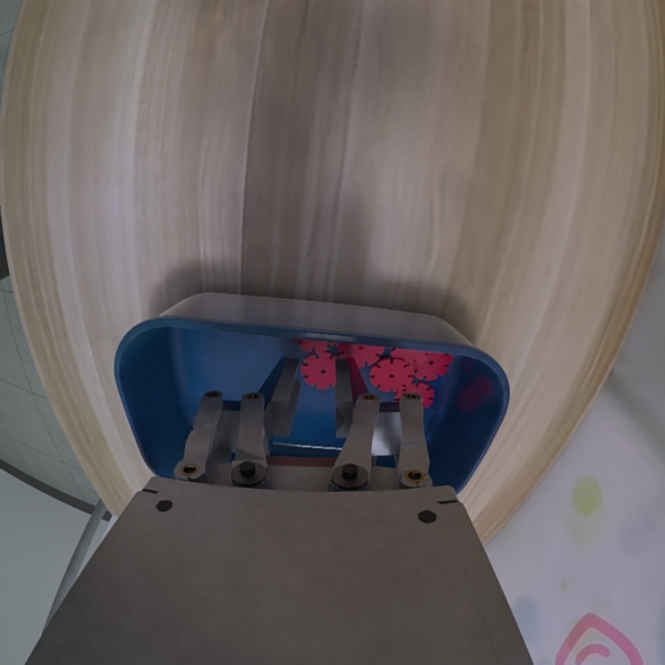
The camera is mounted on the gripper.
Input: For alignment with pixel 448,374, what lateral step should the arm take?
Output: It comes to 4 in right.
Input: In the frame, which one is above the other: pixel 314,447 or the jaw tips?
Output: The jaw tips appear above pixel 314,447 in the frame.
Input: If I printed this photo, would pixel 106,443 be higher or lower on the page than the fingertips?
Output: Pixel 106,443 is lower in the photo.
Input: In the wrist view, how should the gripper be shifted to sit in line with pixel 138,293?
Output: 5 in left and 2 in up, then it's aligned.
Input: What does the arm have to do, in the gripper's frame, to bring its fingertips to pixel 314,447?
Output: To get to pixel 314,447: 0 in left, 4 in down and 2 in forward.
